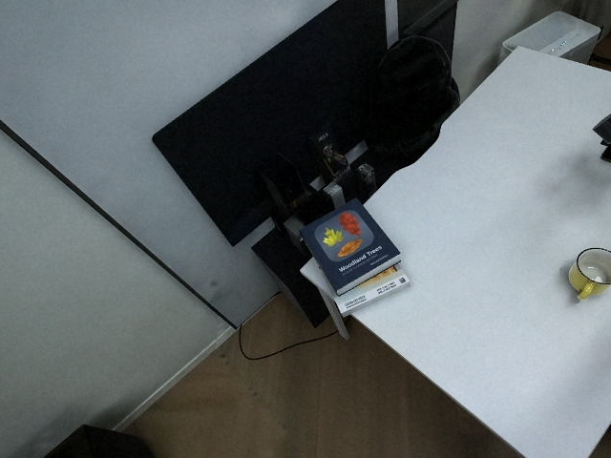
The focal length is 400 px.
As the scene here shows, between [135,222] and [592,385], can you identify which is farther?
[135,222]

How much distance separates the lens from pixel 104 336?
1.397 meters

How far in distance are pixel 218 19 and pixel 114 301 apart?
0.949m

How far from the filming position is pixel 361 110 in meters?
1.565

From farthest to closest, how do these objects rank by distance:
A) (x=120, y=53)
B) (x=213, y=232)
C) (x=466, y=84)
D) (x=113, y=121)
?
(x=466, y=84) > (x=213, y=232) > (x=113, y=121) > (x=120, y=53)

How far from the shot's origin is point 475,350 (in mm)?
1008

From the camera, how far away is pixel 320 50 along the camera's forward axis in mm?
1253

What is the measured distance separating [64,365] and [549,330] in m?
1.496

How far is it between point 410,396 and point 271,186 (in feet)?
3.381

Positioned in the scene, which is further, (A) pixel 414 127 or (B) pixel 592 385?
(A) pixel 414 127

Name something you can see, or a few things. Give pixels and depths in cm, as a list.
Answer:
- white book (384,289): 110.9 cm
- dark blue book (333,247): 116.2 cm
- yellow mug (595,264): 103.6 cm
- rucksack (410,95): 137.0 cm

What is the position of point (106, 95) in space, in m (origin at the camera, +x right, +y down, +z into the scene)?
(-0.467, -0.313, 0.918)

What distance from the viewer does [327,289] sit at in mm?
1179

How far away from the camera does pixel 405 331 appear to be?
1.069 meters

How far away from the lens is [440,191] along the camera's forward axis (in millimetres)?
1270

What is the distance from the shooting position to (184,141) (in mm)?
1123

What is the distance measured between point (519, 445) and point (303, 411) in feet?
3.244

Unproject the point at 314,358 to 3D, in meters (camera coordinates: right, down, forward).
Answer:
(0.040, 0.586, 1.806)
